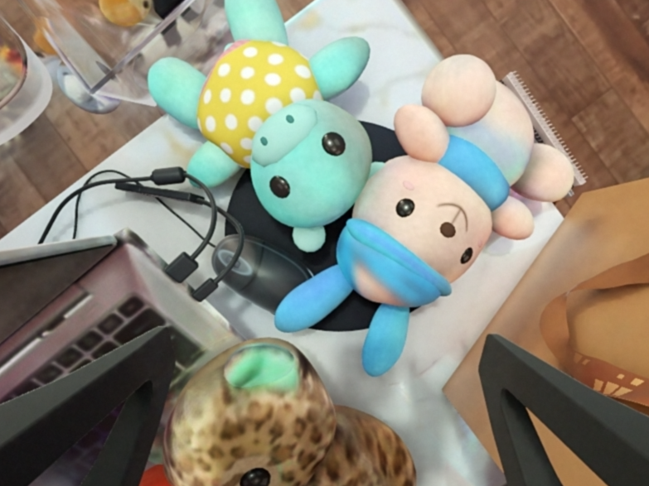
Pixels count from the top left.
Input: Please give the three-axis offset from the jaws to the blue hat plush bunny seen at (486, 146). I need it in mm.
Output: Right: 103 mm, up: 11 mm and forward: 181 mm.
Input: gap between jaw tips and the turquoise plush toy seen at (244, 104)? I need it in mm.
Output: 221 mm.
Input: gap between jaw tips and the spot at (339, 329)? I need it in mm.
Output: 248 mm.
